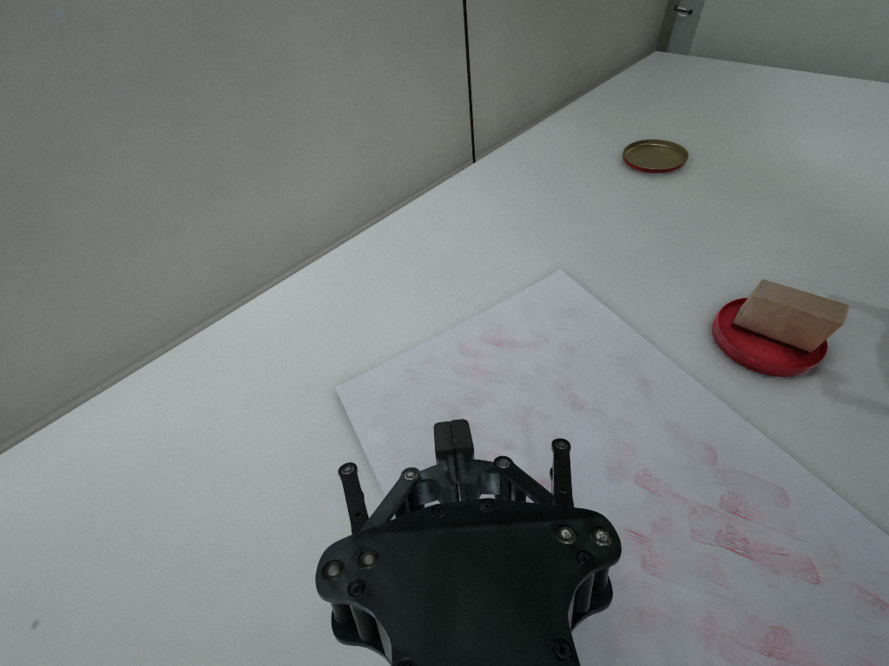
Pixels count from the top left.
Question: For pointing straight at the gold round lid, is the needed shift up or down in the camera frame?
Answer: Go up.

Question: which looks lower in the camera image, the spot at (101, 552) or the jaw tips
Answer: In the camera image, the spot at (101, 552) appears lower than the jaw tips.

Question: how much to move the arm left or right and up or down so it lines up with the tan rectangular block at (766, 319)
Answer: Adjust 213 mm to the right and 19 mm up.

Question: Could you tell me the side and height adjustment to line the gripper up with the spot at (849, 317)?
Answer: That's 293 mm to the right and 10 mm up.

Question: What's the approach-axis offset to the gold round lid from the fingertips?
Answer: Approx. 309 mm.

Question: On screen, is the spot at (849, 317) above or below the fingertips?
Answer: The spot at (849, 317) appears above the fingertips in the picture.

